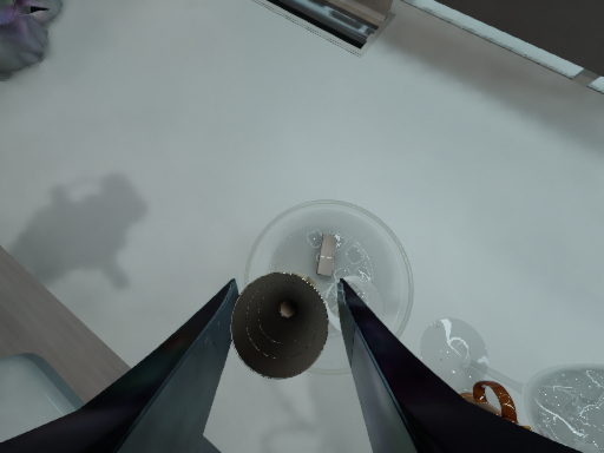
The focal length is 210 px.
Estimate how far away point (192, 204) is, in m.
0.288
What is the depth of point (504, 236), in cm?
27.3
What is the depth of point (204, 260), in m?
0.270
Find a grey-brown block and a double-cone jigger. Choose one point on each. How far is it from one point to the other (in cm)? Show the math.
Grey-brown block: at (326, 247), depth: about 25.8 cm
Double-cone jigger: at (264, 326), depth: about 11.7 cm
Gap in the image plane: about 5.9 cm
Depth gap = 25.8 - 11.7 = 14.1 cm
Total distance = sqrt(gap in the image plane^2 + depth gap^2) = sqrt(5.9^2 + 14.1^2) = 15.3 cm
